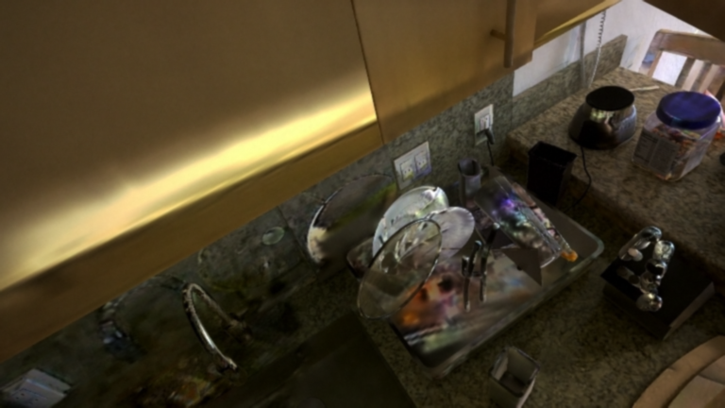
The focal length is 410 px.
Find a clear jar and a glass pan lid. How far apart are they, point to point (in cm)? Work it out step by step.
Clear jar: pixel (683, 152), depth ≈ 92.8 cm
Glass pan lid: pixel (410, 273), depth ≈ 84.9 cm
Gap across the image ≈ 68.5 cm
Depth gap = 92.8 - 84.9 = 7.9 cm
Total distance = √(gap across the image² + depth gap²) = √(68.5² + 7.9²) = 69.0 cm
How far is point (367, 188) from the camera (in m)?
1.027
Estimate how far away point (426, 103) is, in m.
0.578
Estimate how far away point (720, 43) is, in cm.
118.9
